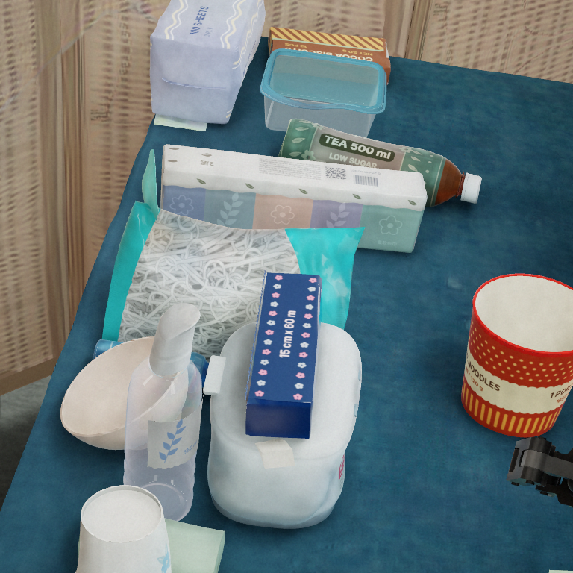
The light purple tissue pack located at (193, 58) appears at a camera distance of 1487 mm.
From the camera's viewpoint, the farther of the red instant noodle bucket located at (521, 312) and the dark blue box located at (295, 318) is the red instant noodle bucket.
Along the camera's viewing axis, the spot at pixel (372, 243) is 1362 mm out.
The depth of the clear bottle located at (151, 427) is 966 mm.
